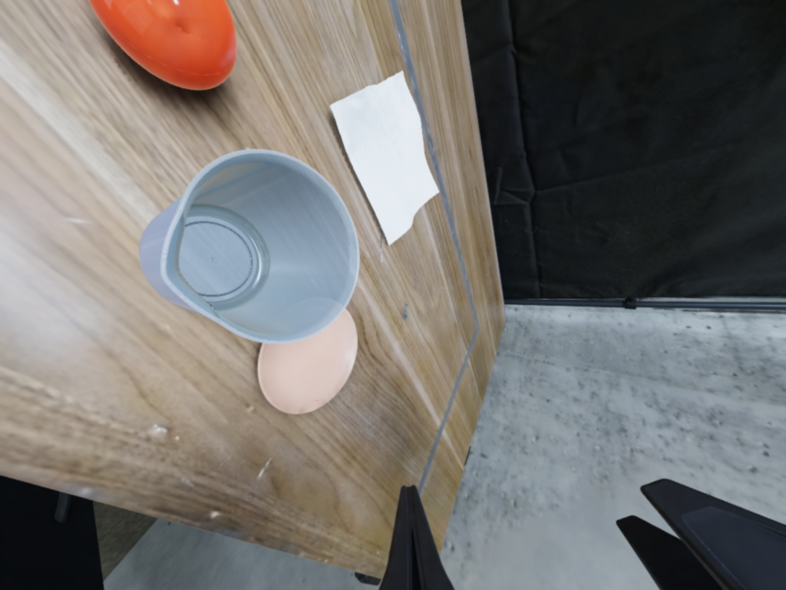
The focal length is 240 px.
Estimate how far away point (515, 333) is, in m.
0.836
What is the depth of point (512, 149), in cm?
56.0
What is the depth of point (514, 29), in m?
0.434
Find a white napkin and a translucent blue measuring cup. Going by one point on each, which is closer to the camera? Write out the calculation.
White napkin: at (378, 120), depth ~ 26.6 cm
Translucent blue measuring cup: at (275, 216), depth ~ 14.8 cm
Depths: 14.8 < 26.6
Closer: translucent blue measuring cup
